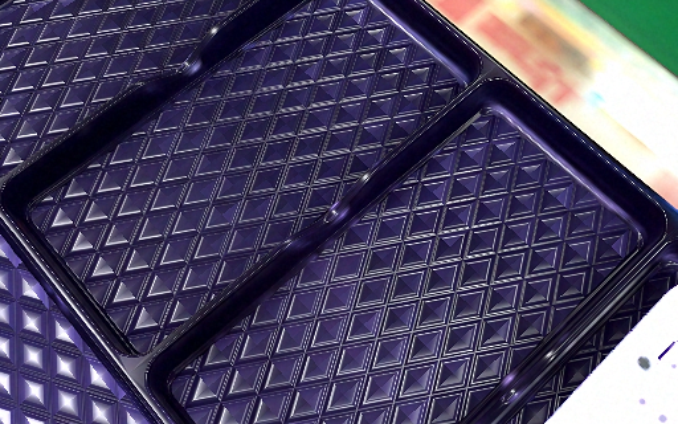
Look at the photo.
Let me check the distance from point (412, 82) to point (427, 213).
a: 0.052 m b: 0.105 m c: 0.149 m d: 0.074 m
a
depth of point (603, 316)
a: 0.242 m b: 0.152 m
a
Which of point (412, 82) or point (568, 420) is the shorter distance from the camera?
a: point (568, 420) b: point (412, 82)
a
Work out how far point (211, 105) is from point (568, 420).
a: 0.158 m b: 0.256 m
a
Depth of point (211, 105) from the viewer?
a: 0.276 m b: 0.416 m
a
